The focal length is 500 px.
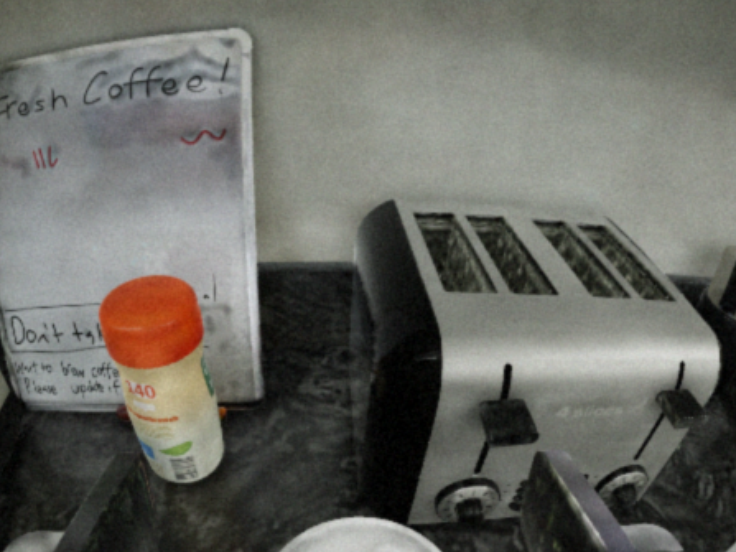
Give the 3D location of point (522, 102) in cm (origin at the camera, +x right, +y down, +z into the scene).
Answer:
(15.2, -17.2, 46.0)

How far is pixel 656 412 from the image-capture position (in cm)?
31.5

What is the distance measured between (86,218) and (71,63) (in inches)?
5.79

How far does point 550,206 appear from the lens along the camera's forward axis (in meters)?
0.52

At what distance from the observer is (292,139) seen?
45.8 centimetres

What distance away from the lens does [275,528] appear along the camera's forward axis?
14.13 inches

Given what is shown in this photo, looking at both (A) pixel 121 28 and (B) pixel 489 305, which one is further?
(A) pixel 121 28

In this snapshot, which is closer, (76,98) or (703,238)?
(76,98)

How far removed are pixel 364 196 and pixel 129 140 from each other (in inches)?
9.08

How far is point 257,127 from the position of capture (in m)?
0.45

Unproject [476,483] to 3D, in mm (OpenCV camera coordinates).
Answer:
(79, 144, 326)

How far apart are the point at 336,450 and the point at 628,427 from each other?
254mm

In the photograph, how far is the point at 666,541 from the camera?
2.83 inches

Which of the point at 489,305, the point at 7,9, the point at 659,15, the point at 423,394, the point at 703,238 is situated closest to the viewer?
the point at 423,394

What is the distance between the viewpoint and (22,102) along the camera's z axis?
0.37 metres

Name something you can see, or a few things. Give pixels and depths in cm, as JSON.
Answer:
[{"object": "creamer bottle", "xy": [190, 449], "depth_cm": 36.2}, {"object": "silver toaster", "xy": [433, 287], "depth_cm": 33.0}]

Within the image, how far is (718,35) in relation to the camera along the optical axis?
0.42 metres

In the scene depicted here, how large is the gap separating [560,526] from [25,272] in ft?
1.60
